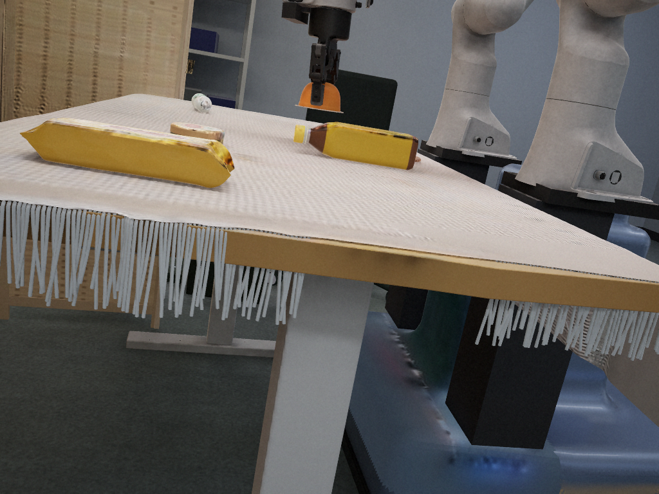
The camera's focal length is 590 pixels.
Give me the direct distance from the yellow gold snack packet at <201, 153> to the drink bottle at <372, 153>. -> 0.470 meters
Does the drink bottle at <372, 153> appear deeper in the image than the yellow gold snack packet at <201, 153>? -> yep
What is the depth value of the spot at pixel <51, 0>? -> 1.635 meters
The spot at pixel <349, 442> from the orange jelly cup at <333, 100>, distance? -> 0.741 meters
